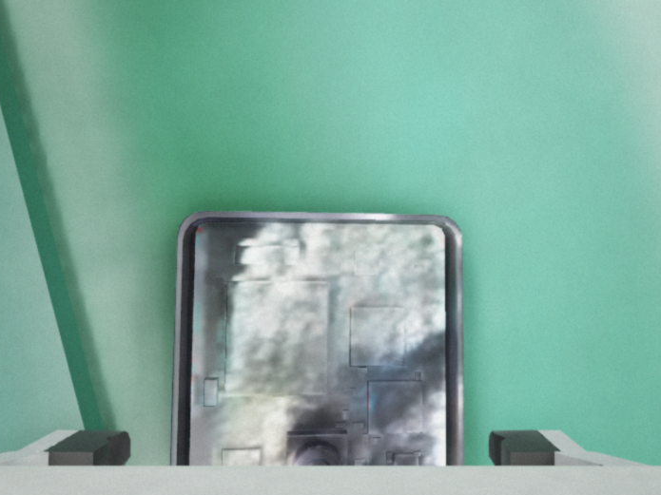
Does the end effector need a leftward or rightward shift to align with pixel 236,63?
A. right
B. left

B

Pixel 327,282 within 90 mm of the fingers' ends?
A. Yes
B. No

A

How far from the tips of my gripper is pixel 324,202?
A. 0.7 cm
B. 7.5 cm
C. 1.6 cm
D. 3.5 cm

B

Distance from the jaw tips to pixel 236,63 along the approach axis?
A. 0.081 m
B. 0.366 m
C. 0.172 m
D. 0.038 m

D

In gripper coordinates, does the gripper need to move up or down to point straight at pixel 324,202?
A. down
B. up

B

